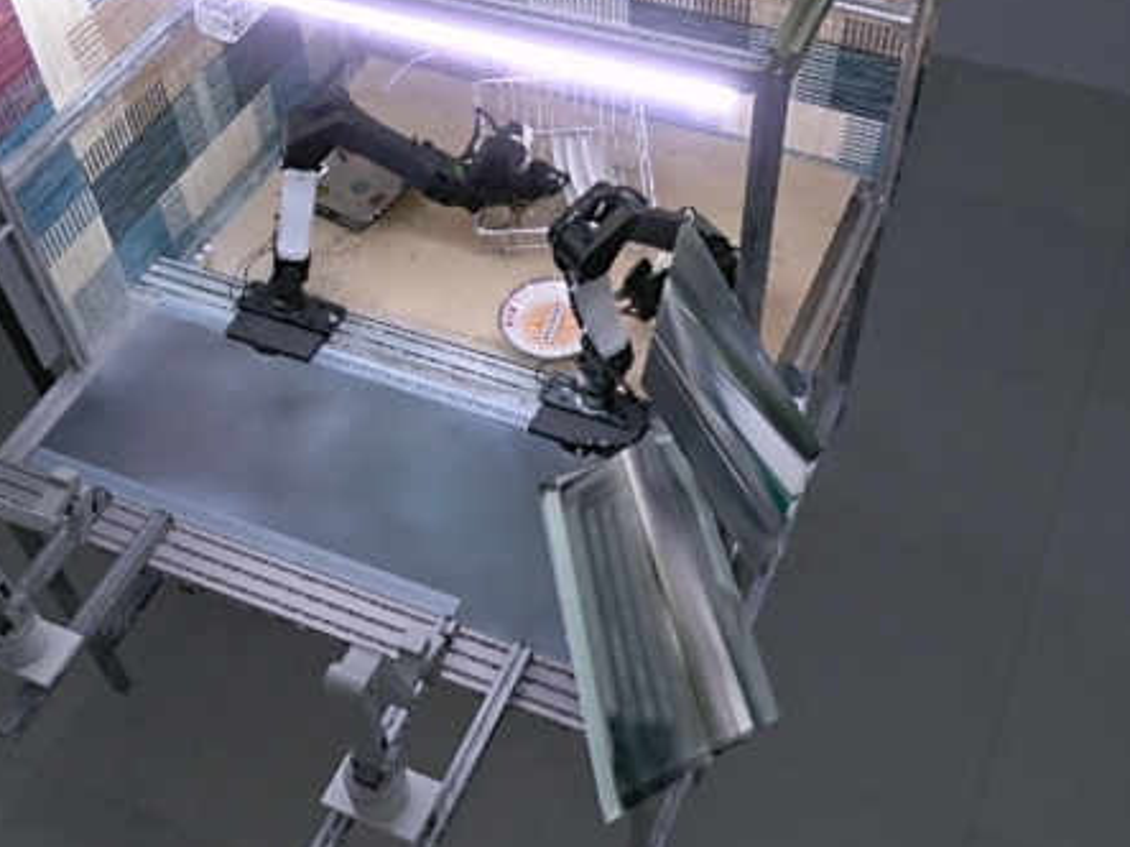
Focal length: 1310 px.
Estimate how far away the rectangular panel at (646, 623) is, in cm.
160.1
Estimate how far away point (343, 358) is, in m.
2.344
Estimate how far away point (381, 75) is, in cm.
283.1
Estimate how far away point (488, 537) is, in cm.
210.3
